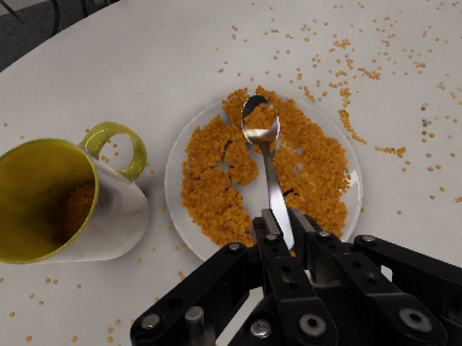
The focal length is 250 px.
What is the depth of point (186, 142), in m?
0.257
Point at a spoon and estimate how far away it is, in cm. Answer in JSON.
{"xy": [282, 215], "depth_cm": 15.6}
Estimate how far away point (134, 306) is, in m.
0.225
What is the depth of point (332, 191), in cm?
24.1
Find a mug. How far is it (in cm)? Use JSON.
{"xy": [23, 198], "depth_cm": 19.3}
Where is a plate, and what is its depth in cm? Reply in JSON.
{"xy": [175, 199], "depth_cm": 23.8}
